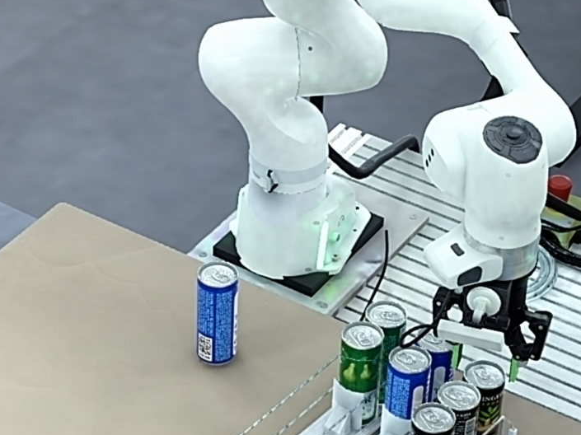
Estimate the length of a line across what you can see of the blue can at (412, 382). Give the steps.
True size ≈ 5.2 cm
Opposite edges: (386, 380), (429, 384)
Size in pixels = sqrt((429 - 386)^2 + (384 - 380)^2) = 43 px
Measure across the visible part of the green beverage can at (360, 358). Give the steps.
True size ≈ 8.8 cm
Opposite edges: (358, 392), (363, 321)
Size in pixels = sqrt((363 - 358)^2 + (392 - 321)^2) = 71 px
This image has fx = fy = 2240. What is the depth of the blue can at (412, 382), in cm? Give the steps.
Depth = focal length * true size / size in pixels = 2240 * 5.2 / 43 = 270.9 cm
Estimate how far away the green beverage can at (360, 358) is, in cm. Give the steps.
Depth = focal length * true size / size in pixels = 2240 * 8.8 / 71 = 277.6 cm
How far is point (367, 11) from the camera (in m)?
2.648
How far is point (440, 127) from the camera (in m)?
2.554
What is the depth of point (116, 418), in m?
2.807
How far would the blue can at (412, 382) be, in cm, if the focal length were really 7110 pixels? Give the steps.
Depth = focal length * true size / size in pixels = 7110 * 5.2 / 43 = 859.8 cm
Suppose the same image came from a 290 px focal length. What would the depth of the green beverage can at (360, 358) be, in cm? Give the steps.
Depth = focal length * true size / size in pixels = 290 * 8.8 / 71 = 35.9 cm
